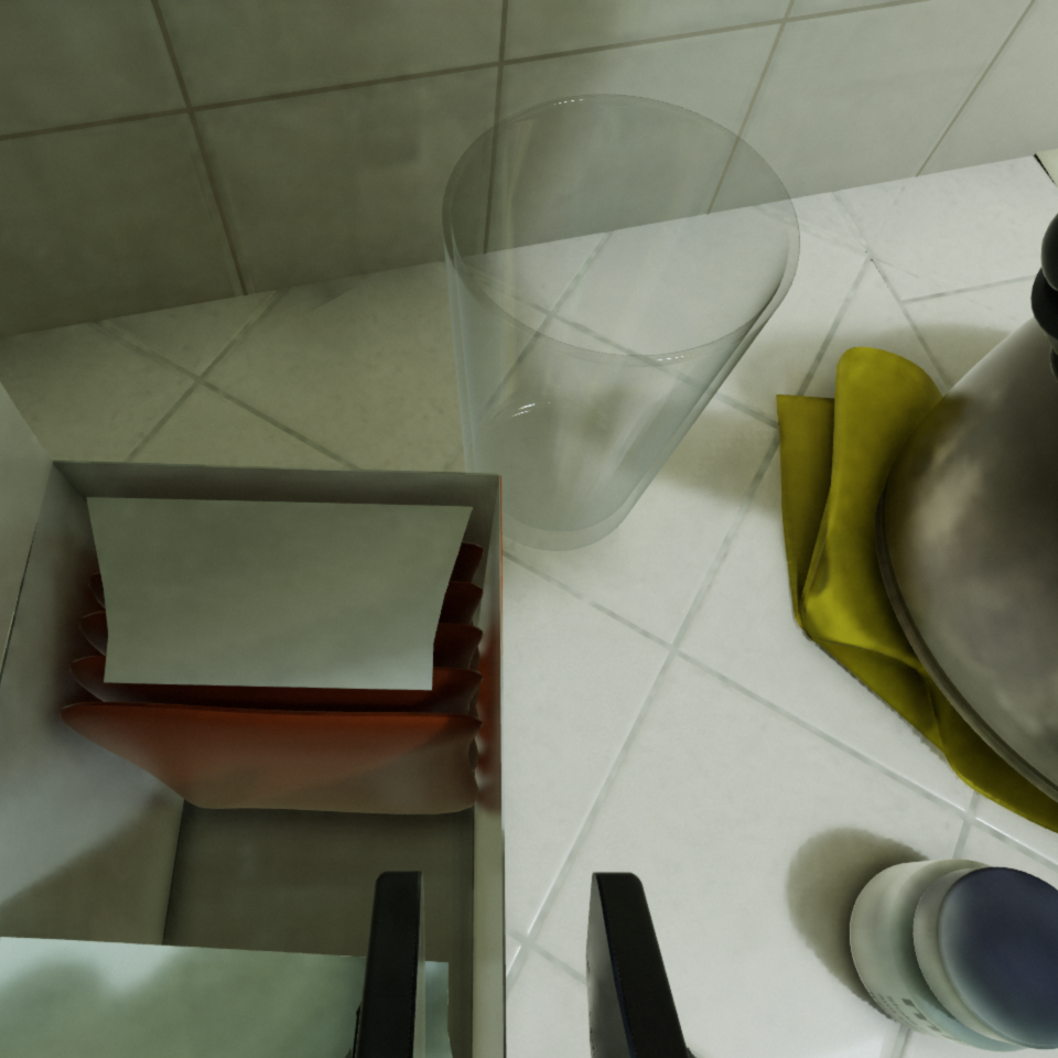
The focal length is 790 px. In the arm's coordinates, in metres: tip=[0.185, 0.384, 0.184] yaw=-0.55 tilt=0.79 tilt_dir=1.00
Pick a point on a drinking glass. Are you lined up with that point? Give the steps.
Drinking glass: at (605, 239)
Spot straight below the gripper: (472, 904)
Error right in the picture: about 0.041 m
Error up in the picture: about 0.190 m
Picture right, in the arm's axes = (cos(yaw), sin(yaw)) = (cos(-0.55), sin(-0.55)) = (0.853, -0.523)
Picture up, in the arm's axes = (-sin(yaw), cos(yaw)) = (0.523, 0.853)
Move = error right * picture right + error up * picture up = 0.041 * (0.853, -0.523) + 0.190 * (0.523, 0.853) = (0.134, 0.141) m
New position = tip + move = (0.185, 0.384) + (0.134, 0.141) = (0.319, 0.525) m
Length of the move = sqrt(0.134^2 + 0.141^2) = 0.195 m
Lined up (within 0.02 m)? 0.195 >= 0.02, so no
